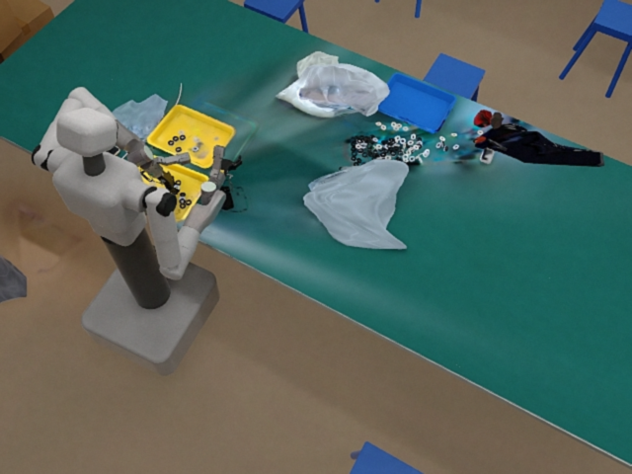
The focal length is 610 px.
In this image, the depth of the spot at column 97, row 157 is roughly 2.00 metres.
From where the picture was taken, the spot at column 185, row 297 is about 2.89 metres away.
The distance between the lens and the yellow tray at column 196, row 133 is 2.78 metres.
